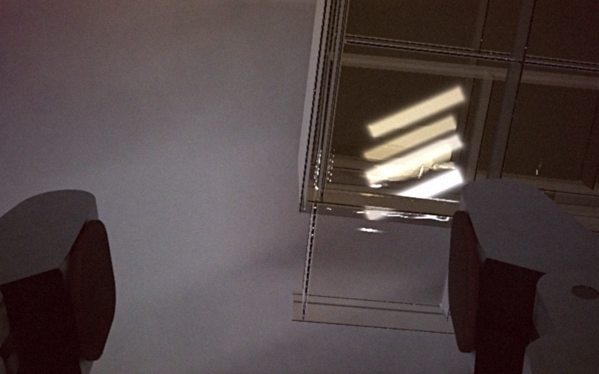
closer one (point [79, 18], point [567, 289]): point [567, 289]
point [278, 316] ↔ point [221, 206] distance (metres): 0.074
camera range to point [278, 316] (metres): 0.381
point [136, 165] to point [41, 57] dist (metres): 0.073
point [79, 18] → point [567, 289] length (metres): 0.286
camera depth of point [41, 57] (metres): 0.342
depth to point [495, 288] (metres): 0.143
